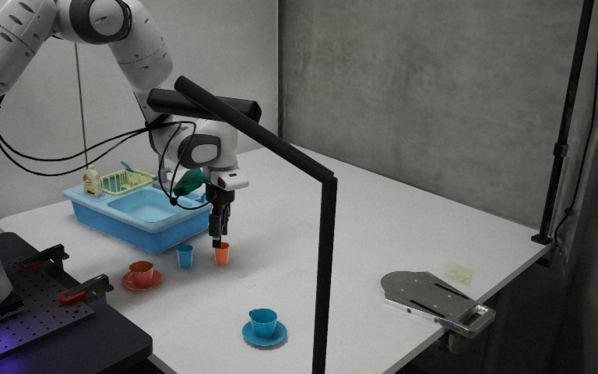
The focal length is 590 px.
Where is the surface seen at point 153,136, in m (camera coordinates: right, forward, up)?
(-0.350, 1.429, 0.121)

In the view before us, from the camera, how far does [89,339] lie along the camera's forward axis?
3.568 ft

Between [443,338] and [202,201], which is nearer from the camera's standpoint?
[443,338]

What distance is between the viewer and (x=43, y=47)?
1714mm

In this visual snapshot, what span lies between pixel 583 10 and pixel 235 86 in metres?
1.24

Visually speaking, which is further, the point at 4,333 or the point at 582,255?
the point at 582,255

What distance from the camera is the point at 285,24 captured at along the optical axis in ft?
7.96

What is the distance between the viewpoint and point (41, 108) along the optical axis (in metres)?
1.77

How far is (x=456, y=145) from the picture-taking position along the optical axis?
2.00m

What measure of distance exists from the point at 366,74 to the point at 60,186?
1135 mm

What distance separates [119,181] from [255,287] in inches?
26.59

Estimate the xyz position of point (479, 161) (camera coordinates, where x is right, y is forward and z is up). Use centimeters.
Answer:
(59.5, 195.6, 8.4)

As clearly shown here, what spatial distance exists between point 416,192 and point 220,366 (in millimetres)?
1139

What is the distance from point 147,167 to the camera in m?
2.11

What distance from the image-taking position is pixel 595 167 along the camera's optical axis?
1.74m

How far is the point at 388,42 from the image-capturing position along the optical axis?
209.5 cm

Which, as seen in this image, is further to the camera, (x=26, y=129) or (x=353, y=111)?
(x=353, y=111)

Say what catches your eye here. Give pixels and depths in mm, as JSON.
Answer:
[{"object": "blue cup", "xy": [267, 318], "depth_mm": 1316}, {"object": "grey mounting plate", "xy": [428, 298], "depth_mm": 1438}, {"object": "orange cup", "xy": [219, 259], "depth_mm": 1564}, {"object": "yellow sticky note", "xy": [459, 276], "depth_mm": 1578}, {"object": "blue toy sink", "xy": [137, 203], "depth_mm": 1779}, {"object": "cream toy soap bottle", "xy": [93, 187], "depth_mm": 1686}]
